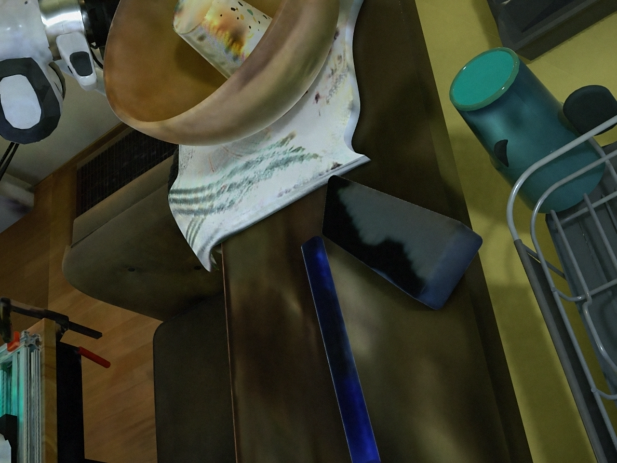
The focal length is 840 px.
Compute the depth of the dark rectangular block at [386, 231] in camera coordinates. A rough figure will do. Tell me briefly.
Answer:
69 centimetres, roughly.
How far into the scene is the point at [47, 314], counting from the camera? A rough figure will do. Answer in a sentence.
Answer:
The camera is 170 centimetres from the point at [47, 314].
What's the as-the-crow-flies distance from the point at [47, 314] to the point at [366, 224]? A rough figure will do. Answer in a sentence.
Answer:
My estimate is 116 centimetres.
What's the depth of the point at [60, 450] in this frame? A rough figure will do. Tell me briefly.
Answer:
Roughly 157 centimetres.
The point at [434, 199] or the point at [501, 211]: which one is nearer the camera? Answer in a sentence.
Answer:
The nearer one is the point at [434, 199].
